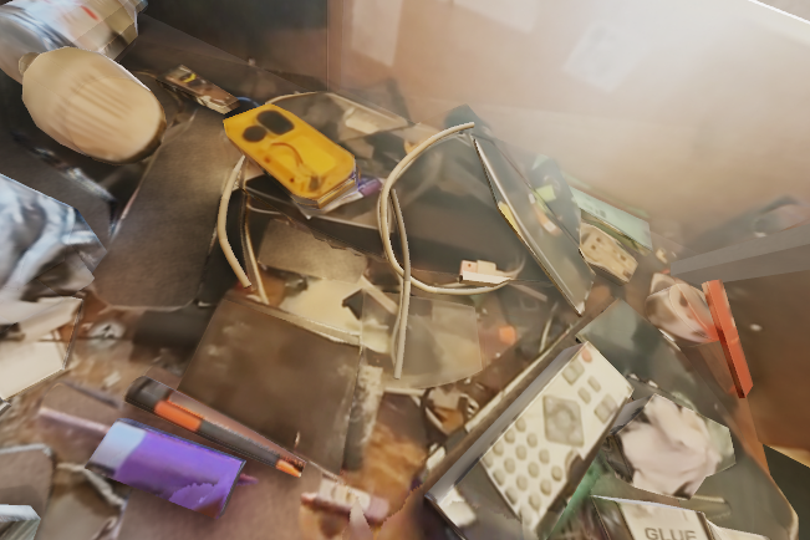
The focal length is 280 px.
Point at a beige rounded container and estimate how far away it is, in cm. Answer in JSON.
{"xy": [72, 98], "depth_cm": 17.5}
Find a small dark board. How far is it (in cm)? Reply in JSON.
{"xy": [177, 83], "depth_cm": 28.2}
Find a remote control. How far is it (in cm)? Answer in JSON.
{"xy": [512, 512], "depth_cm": 13.9}
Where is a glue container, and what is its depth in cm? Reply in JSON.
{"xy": [667, 533], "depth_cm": 14.9}
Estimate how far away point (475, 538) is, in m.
0.131
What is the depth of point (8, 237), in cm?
14.1
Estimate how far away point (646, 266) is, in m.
0.286
